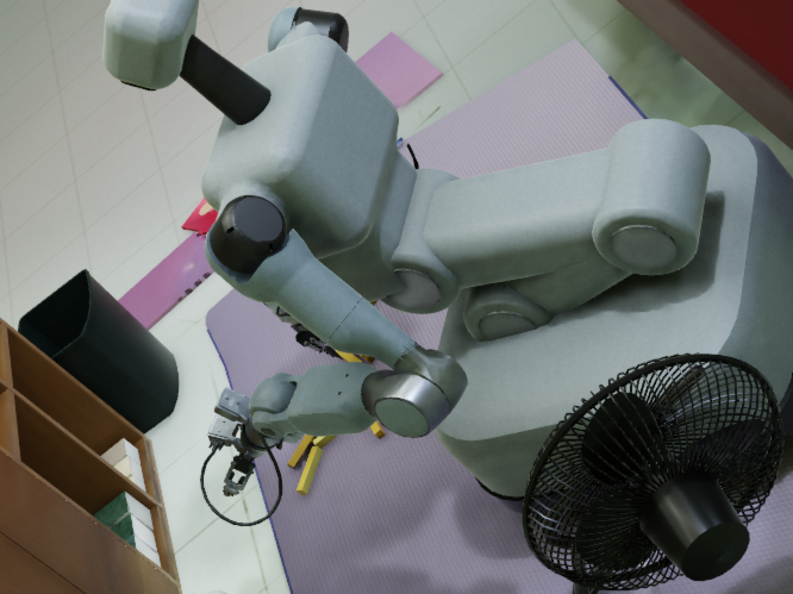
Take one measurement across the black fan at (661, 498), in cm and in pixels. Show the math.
Actual size ≈ 28.5 cm
Edge pixels: (598, 391), (709, 579)
Size in the image = √((709 − 598)² + (579 − 391)²) = 218 px
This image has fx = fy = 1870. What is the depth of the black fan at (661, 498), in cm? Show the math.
Distance from the camera = focal length × actual size ÷ size in the image = 1870 × 28.5 ÷ 218 = 244.5 cm
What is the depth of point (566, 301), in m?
2.907
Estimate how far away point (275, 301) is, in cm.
274.5
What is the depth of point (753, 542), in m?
2.774
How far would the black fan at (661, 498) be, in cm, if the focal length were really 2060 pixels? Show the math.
Distance from the camera = focal length × actual size ÷ size in the image = 2060 × 28.5 ÷ 218 = 269.3 cm
